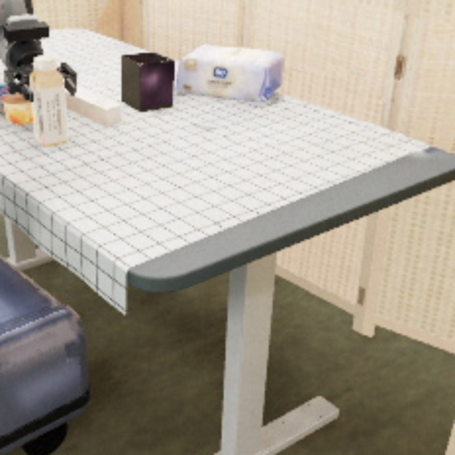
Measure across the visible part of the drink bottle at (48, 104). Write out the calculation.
Actual size: about 14.5 cm
Opposite edges: (45, 70), (52, 144)
Size in the image = sqrt((52 - 45)^2 + (144 - 70)^2) = 74 px
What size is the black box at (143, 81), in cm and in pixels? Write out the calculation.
Actual size: about 12.5 cm
Opposite edges: (121, 81), (174, 81)
Size in the image = 174 - 121 = 53 px
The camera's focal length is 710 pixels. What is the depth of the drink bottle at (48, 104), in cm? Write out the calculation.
Distance = focal length * actual size / size in the image = 710 * 14.5 / 74 = 139.1 cm
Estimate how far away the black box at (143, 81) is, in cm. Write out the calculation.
Distance = focal length * actual size / size in the image = 710 * 12.5 / 53 = 167.5 cm
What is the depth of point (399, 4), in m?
1.642
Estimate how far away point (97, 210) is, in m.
1.176
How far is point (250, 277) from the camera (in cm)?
135.1
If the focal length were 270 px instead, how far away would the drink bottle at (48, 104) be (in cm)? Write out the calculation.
Distance = focal length * actual size / size in the image = 270 * 14.5 / 74 = 52.9 cm
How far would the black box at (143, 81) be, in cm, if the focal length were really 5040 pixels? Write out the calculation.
Distance = focal length * actual size / size in the image = 5040 * 12.5 / 53 = 1188.7 cm
